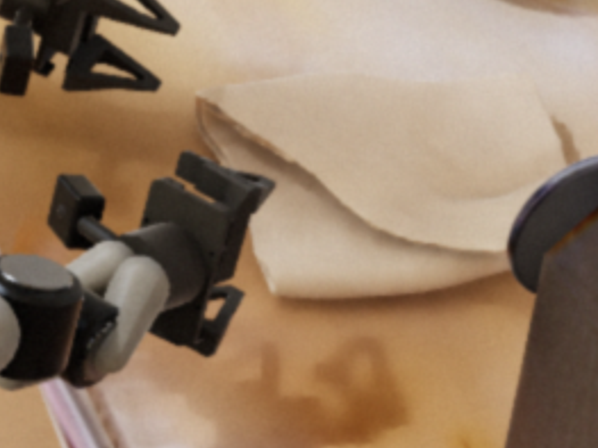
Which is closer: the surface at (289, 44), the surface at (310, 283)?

the surface at (310, 283)

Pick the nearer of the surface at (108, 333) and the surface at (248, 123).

the surface at (108, 333)

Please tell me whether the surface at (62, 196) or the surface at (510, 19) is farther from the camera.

the surface at (510, 19)

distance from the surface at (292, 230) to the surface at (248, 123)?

roughly 0.3 feet

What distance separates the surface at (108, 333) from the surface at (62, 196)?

roughly 0.5 feet

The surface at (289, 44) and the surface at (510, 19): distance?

roughly 0.7 feet

